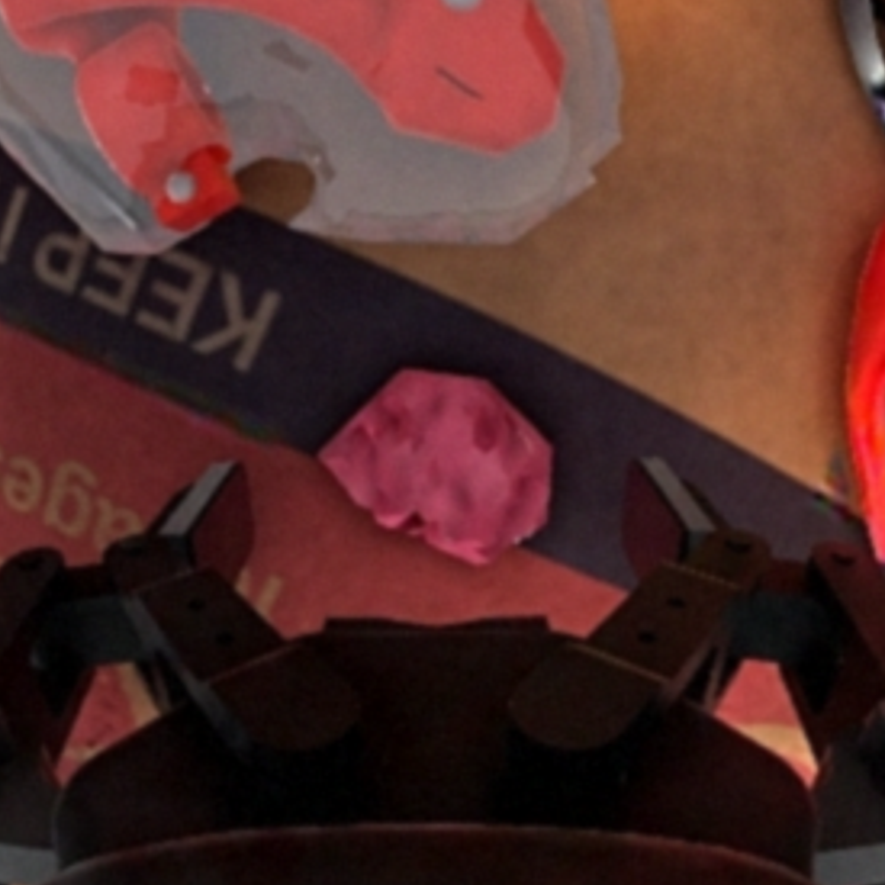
The pink scrap at pixel (423, 442) — how wide is it in reality? Roughly is fine. Write numbers in words.
five centimetres
Depth to the pink scrap at pixel (423, 442), please. Roughly is fine. Write numbers in words.
seventeen centimetres
